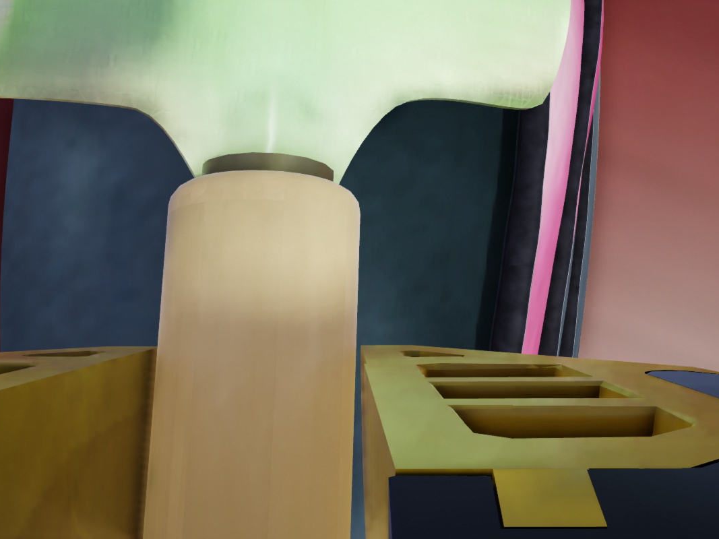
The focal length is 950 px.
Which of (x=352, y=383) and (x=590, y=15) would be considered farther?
(x=590, y=15)

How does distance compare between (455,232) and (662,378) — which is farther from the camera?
(455,232)

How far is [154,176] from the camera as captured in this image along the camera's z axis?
0.151 meters

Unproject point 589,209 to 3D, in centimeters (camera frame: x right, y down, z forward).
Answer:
(4.0, -1.0, 16.4)

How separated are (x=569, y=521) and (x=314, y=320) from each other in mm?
56

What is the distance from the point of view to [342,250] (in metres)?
0.090

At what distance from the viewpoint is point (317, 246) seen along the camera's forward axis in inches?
3.45

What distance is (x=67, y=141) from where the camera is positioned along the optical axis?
0.153m

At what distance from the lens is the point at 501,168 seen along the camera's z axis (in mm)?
152

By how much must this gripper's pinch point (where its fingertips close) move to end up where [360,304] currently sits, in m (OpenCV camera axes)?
(0.010, -0.008, 0.054)

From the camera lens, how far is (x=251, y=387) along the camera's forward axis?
8.3cm

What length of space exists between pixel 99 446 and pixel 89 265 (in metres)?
0.078

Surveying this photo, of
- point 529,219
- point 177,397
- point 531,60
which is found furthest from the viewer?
point 529,219

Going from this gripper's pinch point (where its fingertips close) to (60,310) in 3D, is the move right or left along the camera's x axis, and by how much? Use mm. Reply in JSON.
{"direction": "left", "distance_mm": 37}

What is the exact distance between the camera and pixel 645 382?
61 millimetres

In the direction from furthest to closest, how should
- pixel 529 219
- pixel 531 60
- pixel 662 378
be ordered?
pixel 529 219
pixel 531 60
pixel 662 378

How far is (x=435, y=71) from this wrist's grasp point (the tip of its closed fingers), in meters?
0.039

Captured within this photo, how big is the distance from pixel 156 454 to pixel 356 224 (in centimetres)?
2.9

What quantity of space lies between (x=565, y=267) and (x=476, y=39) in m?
0.058

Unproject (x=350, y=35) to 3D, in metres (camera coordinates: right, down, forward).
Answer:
(-0.001, -0.024, 0.099)

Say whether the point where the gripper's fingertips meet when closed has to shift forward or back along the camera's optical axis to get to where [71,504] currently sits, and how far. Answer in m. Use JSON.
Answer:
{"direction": "back", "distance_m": 0.028}

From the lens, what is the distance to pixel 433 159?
0.155 metres

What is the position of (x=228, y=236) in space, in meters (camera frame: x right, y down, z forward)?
(-0.012, -0.003, 0.086)

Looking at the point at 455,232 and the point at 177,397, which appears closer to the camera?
the point at 177,397

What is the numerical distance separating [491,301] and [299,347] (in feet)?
0.229

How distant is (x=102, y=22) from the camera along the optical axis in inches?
3.64
